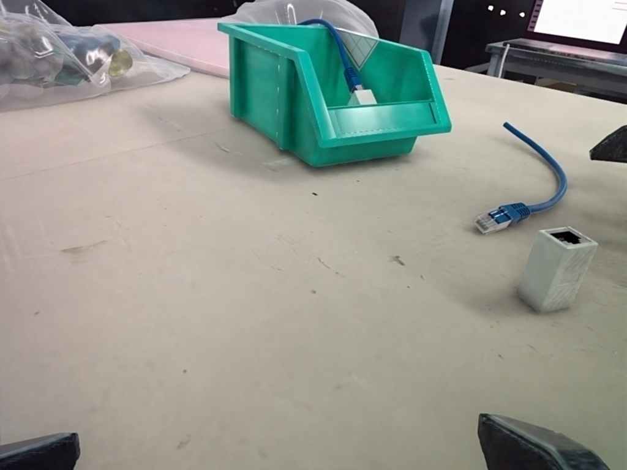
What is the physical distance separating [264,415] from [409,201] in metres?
0.194

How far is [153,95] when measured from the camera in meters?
0.482

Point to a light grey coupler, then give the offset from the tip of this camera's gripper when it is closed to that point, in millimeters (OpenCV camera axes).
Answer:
(562, 275), offset (117, -26, 105)

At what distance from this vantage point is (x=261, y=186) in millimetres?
311

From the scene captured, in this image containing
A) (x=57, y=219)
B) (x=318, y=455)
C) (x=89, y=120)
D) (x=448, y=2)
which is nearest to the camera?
(x=318, y=455)

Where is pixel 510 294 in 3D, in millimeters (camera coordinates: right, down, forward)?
(95, 28, 229)

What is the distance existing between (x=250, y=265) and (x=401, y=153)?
20.5 centimetres

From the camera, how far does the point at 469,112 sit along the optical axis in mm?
540

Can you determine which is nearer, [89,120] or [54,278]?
[54,278]

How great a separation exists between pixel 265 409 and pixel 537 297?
13.6 cm

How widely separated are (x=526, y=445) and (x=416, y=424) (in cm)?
8.3

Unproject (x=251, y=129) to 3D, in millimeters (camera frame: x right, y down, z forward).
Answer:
(-54, -92, 414)

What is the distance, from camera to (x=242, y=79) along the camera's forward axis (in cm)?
41.2

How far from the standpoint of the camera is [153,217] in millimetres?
262

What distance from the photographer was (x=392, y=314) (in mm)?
207

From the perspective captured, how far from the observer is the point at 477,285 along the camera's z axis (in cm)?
23.3

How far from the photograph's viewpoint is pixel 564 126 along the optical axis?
1.717 feet

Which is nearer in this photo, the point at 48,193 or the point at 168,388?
the point at 168,388

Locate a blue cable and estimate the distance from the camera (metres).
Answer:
[352, 84], 0.419 metres
